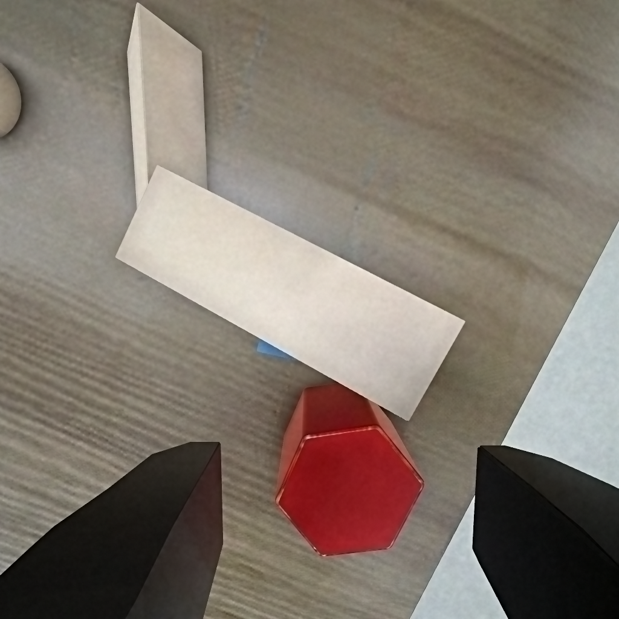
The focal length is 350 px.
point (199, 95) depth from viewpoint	123 mm.
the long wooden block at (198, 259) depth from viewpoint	96 mm.
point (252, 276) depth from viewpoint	93 mm.
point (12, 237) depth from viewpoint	130 mm.
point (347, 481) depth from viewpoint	98 mm.
